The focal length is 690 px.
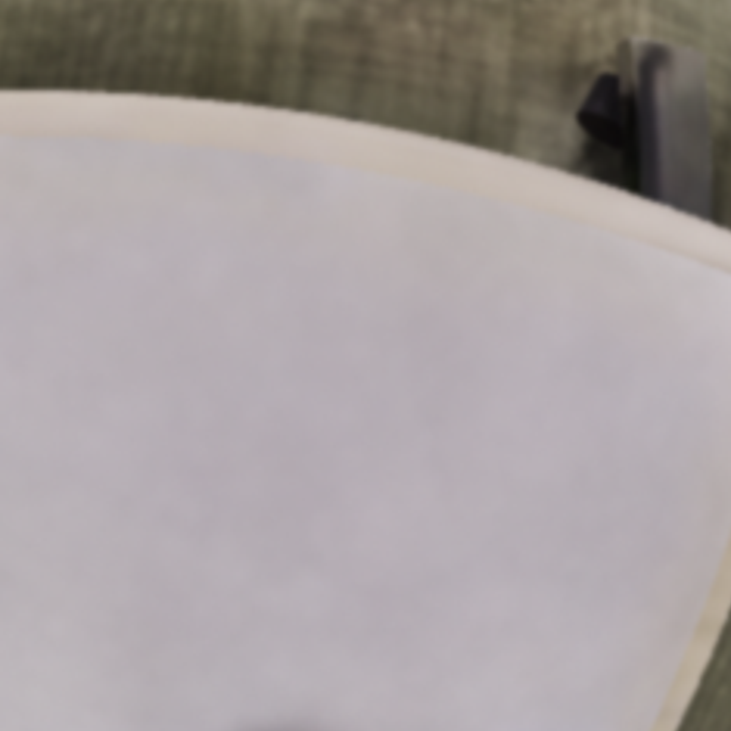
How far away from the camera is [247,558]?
3.72 inches

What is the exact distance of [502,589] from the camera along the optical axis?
0.10m

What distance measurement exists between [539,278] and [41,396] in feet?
0.23

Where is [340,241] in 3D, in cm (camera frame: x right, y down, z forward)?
(-0.3, -1.6, 9.0)

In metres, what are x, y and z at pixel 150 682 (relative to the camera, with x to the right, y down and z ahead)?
(-0.033, 0.048, 0.095)

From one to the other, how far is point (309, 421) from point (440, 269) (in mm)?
27

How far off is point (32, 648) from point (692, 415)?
10.9cm

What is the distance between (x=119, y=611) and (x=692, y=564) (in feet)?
0.30

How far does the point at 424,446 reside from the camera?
95 millimetres

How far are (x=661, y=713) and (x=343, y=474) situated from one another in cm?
7.6

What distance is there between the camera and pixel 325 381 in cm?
9.2

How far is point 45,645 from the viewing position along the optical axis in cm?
9.2

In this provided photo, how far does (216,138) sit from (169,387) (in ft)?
0.11

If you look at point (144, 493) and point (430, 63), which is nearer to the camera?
point (144, 493)

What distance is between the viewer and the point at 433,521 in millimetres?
97

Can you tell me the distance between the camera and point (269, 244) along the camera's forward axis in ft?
0.29

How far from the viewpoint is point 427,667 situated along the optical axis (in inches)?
3.96

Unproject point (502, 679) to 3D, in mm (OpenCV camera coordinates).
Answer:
(23, 50, 103)

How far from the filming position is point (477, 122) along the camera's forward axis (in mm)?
527
